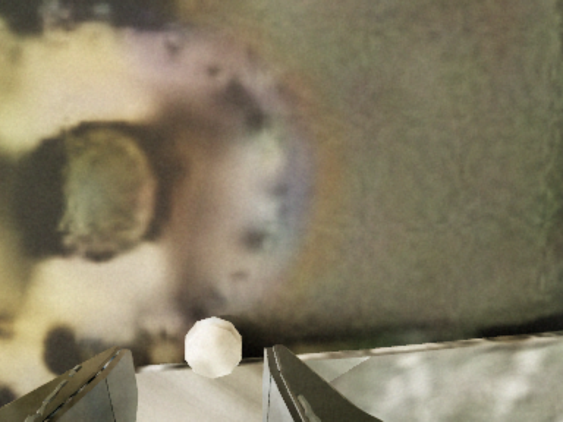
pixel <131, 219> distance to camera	118 mm
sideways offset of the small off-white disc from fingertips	right 2 mm
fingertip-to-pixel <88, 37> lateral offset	left 18 mm
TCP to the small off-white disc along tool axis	10 mm
